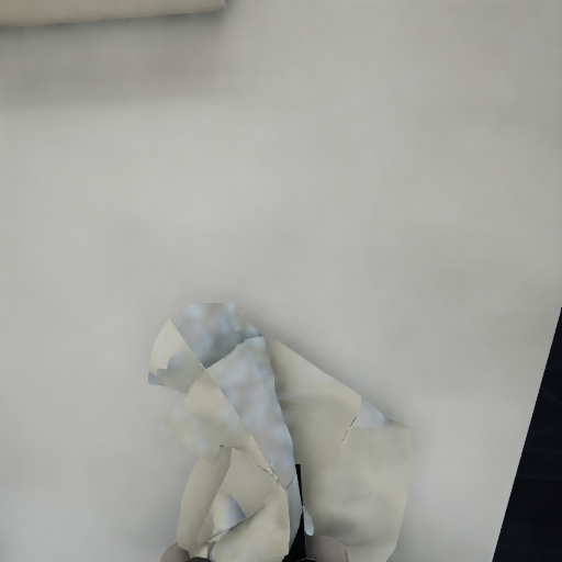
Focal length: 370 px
lens-to-crumpled sheet at pixel (235, 384) distance ... 10.4 cm
farther-by point (521, 530) vs point (11, 19) ... 89.9 cm
point (517, 514) depth value ... 102.3 cm
point (78, 94) distance from viewpoint ... 14.2 cm
distance the crumpled sheet at pixel (235, 384) to point (517, 514) ... 128.8 cm
point (536, 414) distance from viewpoint ... 96.8 cm
depth to point (203, 193) ... 14.8 cm
